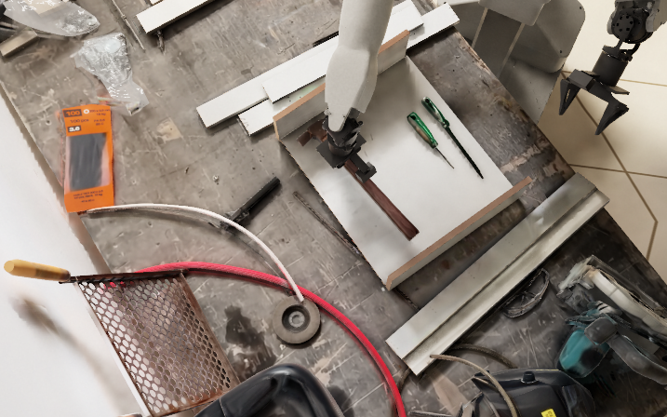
depth from camera for the point at [234, 96]
[m] Number only.

1.73

Which one is more distant from the lens: the rusty barbecue grill at [21, 267] or the circular saw at [616, 301]?

circular saw

Compared with the point at [519, 39], is the point at [383, 239] closer to the camera?

Yes.

What's the camera depth reading for the point at [480, 394]? [m] Number only.

1.46

